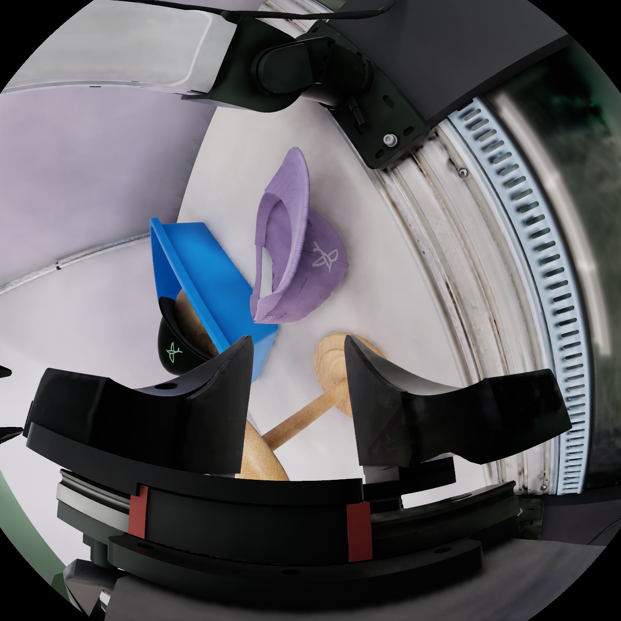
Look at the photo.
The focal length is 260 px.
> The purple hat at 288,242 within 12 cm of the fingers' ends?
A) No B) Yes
A) No
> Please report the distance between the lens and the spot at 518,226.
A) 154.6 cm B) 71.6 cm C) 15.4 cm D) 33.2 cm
C) 15.4 cm
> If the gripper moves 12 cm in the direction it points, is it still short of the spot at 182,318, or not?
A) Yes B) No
A) Yes
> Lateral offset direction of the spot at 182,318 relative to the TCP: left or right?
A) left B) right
A) left
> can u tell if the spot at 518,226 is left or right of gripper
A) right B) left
A) right
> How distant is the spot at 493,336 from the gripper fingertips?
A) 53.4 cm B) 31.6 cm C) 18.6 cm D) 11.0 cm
C) 18.6 cm
